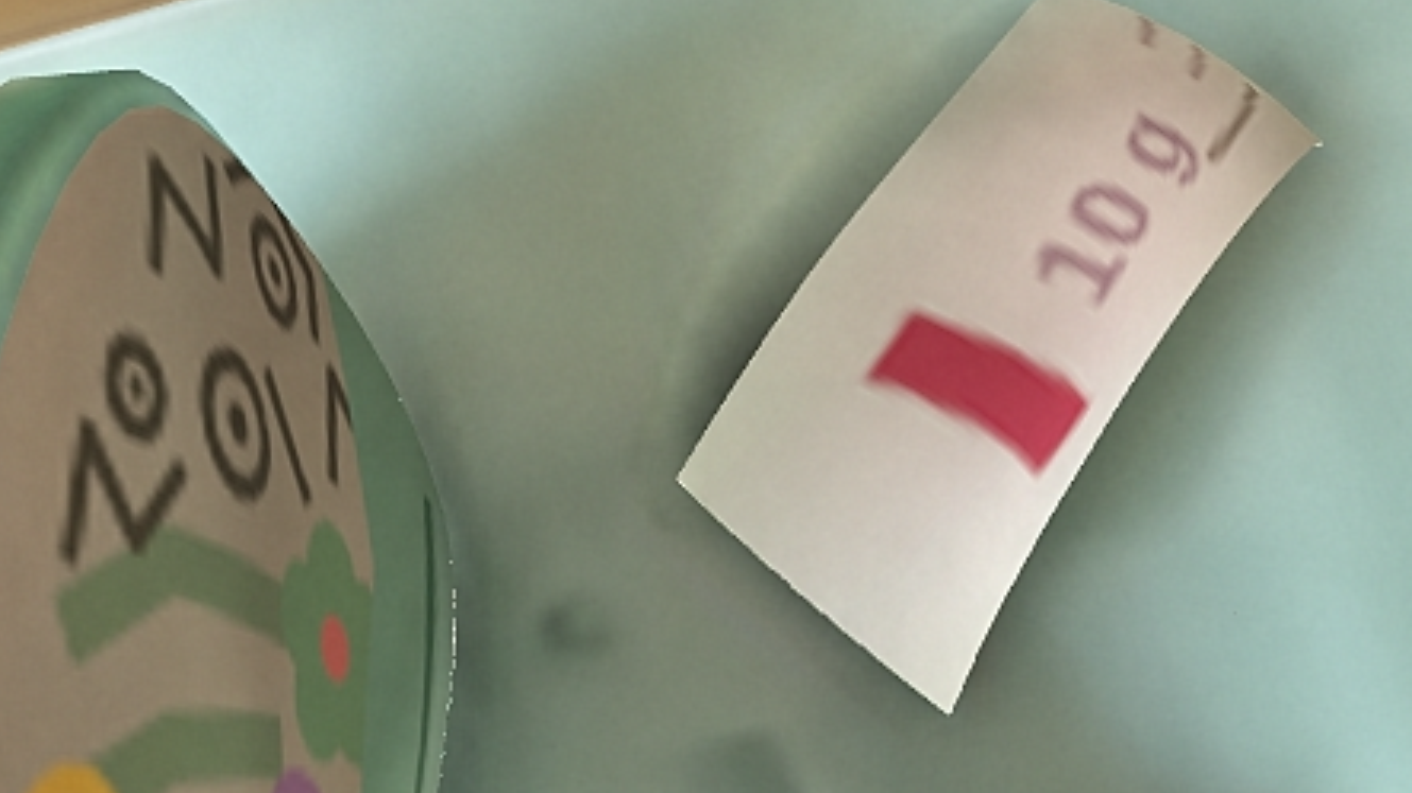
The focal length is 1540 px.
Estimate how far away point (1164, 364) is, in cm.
25.4
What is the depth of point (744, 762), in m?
0.238
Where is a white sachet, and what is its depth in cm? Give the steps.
Pixel: (948, 431)
Endpoints: (808, 601), (1179, 33)
Size in the image = √((1179 - 808)² + (601 - 33)²) = 678 px
Real size ≈ 10.5 cm
Depth = focal length × real size / size in the image = 1540 × 10.5 / 678 = 23.8 cm
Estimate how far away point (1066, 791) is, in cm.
23.4
